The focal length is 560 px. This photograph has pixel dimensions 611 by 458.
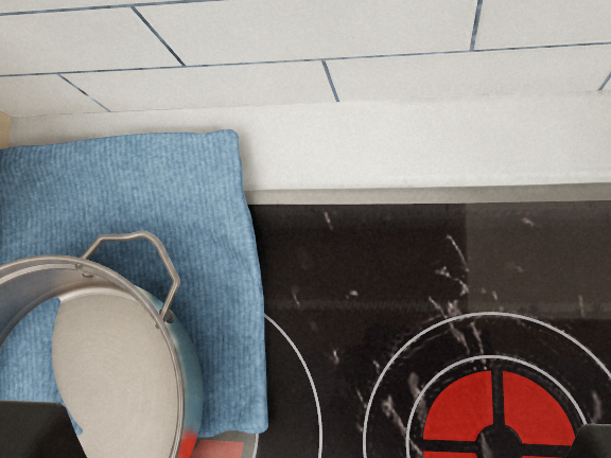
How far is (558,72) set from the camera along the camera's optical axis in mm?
192

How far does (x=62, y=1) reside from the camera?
0.165 metres

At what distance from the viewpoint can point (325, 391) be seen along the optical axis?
0.659 ft

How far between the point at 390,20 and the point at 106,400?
166mm

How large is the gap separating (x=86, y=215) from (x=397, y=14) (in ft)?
0.467

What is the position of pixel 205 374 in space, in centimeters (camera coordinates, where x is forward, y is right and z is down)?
(20.7, -3.6, 5.3)

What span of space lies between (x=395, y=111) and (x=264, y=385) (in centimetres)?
11.5

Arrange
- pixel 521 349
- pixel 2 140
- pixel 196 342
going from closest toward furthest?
1. pixel 521 349
2. pixel 196 342
3. pixel 2 140

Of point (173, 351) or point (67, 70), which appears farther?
point (67, 70)

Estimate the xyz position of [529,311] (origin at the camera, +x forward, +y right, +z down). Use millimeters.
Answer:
(191, 78, 29)

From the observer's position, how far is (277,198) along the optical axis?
218 mm

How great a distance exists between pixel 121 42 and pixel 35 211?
85 millimetres

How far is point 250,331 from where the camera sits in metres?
0.207

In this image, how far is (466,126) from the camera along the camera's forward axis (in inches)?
8.36

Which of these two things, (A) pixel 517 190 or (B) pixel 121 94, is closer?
(A) pixel 517 190

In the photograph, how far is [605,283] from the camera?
0.188 metres

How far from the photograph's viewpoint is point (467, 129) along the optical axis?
21.2 centimetres
